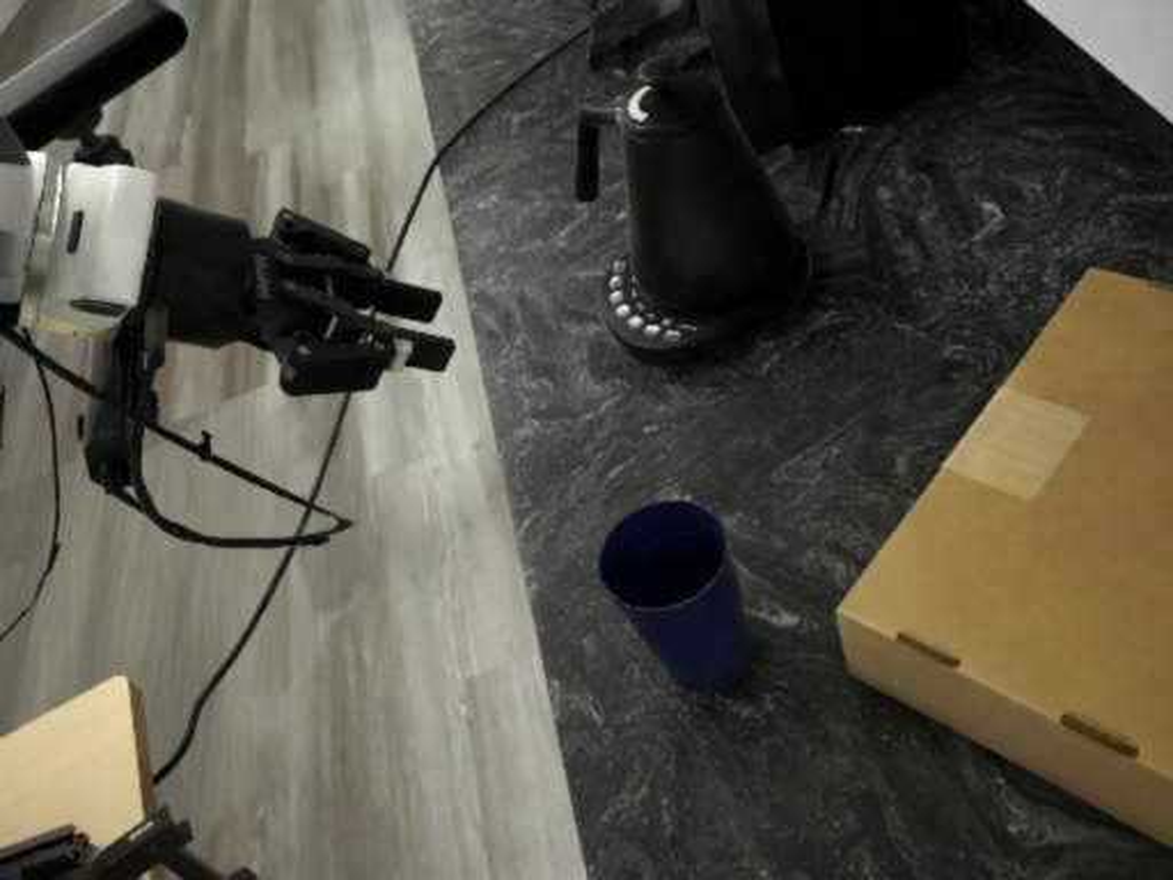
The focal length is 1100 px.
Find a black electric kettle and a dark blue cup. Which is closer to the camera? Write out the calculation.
Black electric kettle: at (731, 246), depth ~ 87.9 cm
Dark blue cup: at (695, 624), depth ~ 65.7 cm
Comparison: 65.7 < 87.9
Closer to the camera: dark blue cup
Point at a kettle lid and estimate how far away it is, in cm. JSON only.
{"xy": [665, 104], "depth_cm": 84.1}
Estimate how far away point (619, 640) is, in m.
0.777
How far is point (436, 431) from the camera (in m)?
2.293
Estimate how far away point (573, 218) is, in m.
1.126
